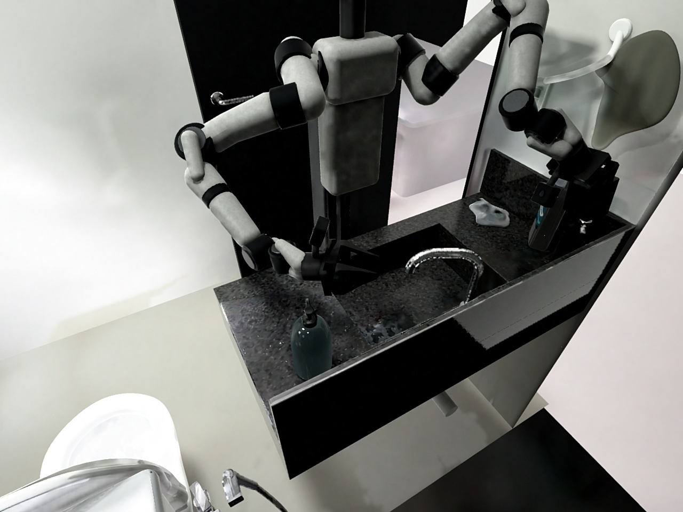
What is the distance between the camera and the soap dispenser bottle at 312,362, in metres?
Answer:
0.722 m
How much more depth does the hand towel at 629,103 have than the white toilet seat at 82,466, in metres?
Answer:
0.137 m
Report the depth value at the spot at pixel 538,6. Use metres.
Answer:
0.767 m
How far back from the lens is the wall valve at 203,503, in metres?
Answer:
0.694 m
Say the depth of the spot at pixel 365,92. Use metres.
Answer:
0.955 m
